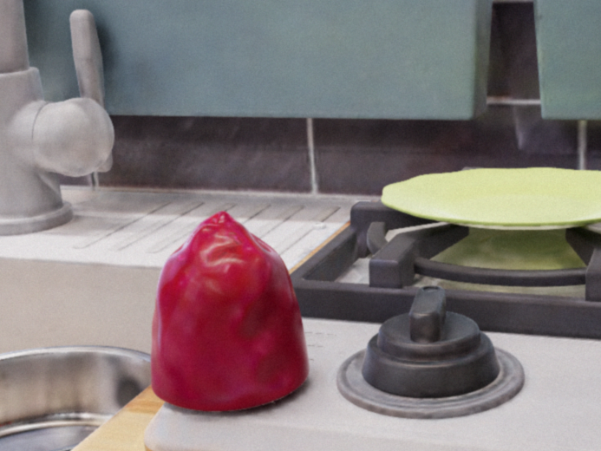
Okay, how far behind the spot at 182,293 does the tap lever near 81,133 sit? 0.21 m.
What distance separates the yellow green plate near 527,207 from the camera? 0.35 m.
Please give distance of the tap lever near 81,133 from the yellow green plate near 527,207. 0.21 m.
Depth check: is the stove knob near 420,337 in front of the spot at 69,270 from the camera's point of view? Yes.
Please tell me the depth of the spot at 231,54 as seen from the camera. 0.48 m.
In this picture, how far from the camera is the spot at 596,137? 0.46 m.
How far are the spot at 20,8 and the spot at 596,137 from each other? 0.27 m.
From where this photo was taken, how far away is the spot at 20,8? 0.48 m.
